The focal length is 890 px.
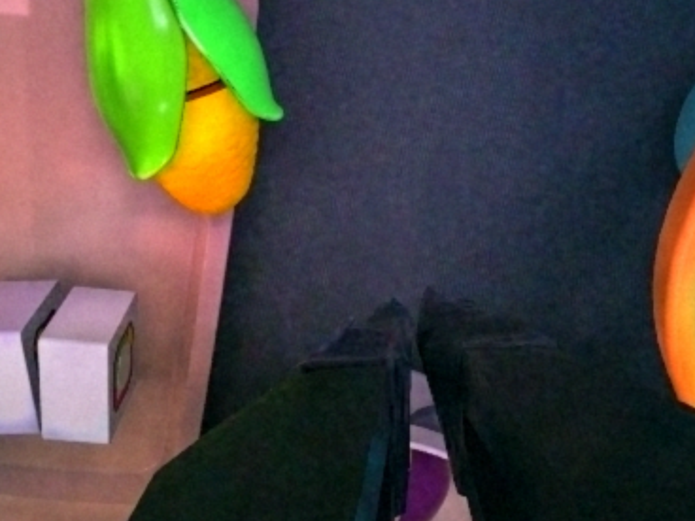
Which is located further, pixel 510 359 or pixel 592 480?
pixel 510 359

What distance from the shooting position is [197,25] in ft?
0.742

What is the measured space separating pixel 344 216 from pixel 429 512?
10.3 cm

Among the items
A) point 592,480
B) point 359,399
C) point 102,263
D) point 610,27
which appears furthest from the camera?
point 102,263

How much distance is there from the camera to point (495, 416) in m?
0.099

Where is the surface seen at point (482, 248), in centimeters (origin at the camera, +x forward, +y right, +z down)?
(30.1, 4.6, -0.4)

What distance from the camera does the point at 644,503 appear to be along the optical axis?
0.070m

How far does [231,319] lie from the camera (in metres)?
0.314

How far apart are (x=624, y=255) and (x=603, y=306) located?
2.0cm

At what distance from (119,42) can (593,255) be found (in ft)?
0.558

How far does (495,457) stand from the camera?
0.102 m

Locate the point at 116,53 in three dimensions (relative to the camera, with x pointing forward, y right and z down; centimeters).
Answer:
(22.5, -5.9, -5.2)

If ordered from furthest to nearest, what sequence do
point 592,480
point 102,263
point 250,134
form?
point 102,263 > point 250,134 > point 592,480

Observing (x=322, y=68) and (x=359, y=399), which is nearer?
(x=359, y=399)

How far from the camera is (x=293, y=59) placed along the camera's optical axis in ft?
0.903

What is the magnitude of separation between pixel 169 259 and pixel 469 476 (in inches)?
7.79

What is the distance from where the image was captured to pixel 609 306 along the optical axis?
0.309 metres

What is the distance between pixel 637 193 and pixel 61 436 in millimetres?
202

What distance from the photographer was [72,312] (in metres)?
0.288

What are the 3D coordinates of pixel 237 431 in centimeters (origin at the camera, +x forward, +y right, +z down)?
(9.4, -1.2, 1.8)

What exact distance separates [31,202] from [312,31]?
10.8 centimetres

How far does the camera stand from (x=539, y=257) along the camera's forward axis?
30.2cm

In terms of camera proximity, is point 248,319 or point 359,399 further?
point 248,319
